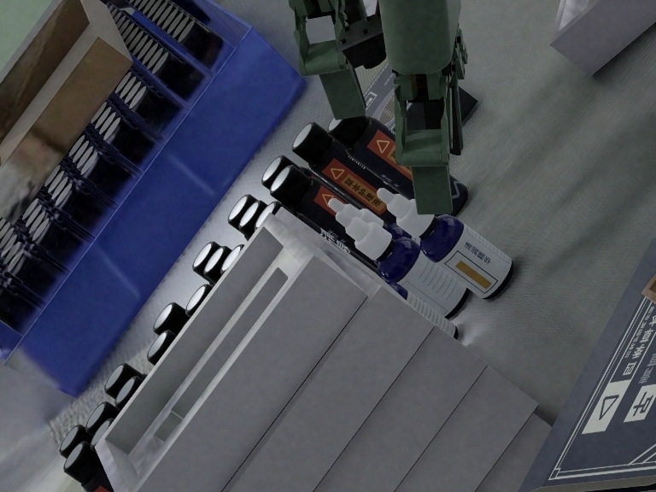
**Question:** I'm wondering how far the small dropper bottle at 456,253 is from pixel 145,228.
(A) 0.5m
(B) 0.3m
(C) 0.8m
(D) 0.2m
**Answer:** (C)

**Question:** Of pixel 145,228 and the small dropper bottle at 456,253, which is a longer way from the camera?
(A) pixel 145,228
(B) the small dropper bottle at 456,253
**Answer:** (A)

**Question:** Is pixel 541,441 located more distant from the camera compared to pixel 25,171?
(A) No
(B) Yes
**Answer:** (A)

